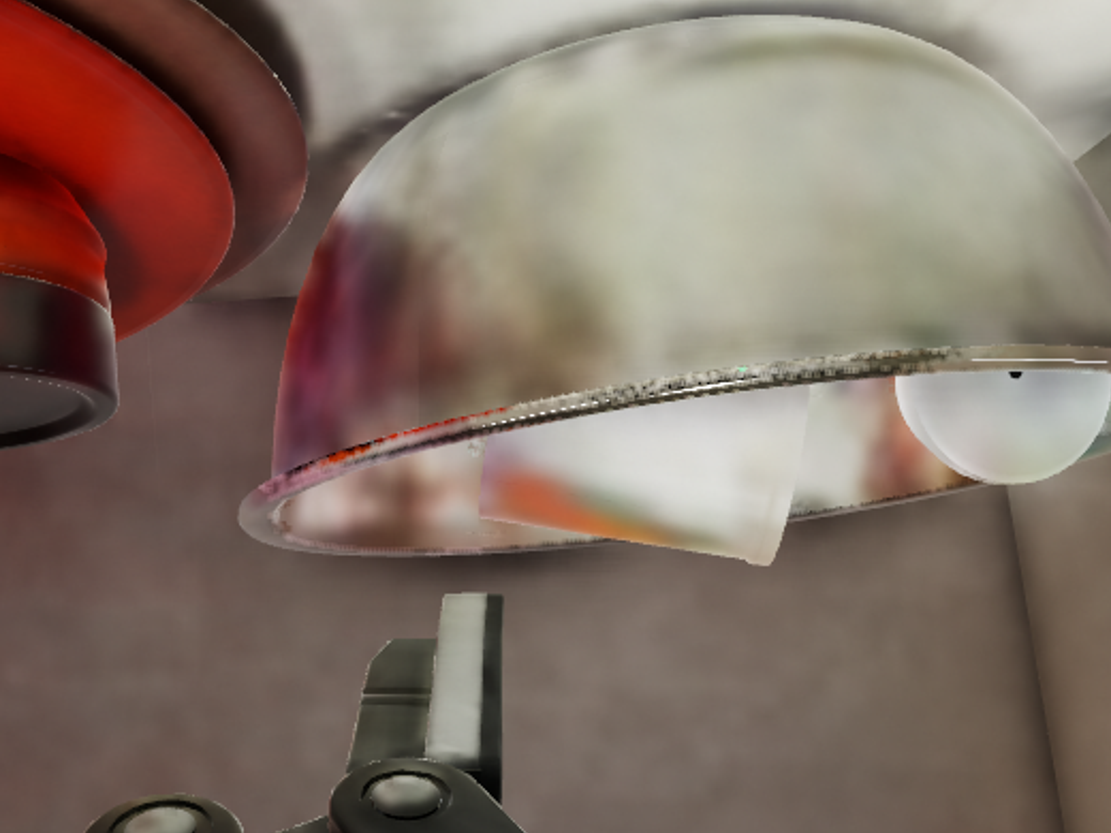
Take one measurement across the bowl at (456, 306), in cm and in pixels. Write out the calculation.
Real size ≈ 13.8 cm
Edges: (290, 327), (1110, 223)
Size in pixels = √((1110 - 290)² + (327 - 223)²) = 827 px
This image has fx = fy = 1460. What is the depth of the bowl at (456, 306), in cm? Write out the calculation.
Distance from the camera = focal length × real size / size in pixels = 1460 × 13.8 / 827 = 24.4 cm
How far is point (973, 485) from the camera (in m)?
0.345
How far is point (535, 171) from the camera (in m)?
0.227
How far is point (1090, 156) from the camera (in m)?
0.343
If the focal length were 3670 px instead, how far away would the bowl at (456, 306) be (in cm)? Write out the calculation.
Distance from the camera = focal length × real size / size in pixels = 3670 × 13.8 / 827 = 61.2 cm
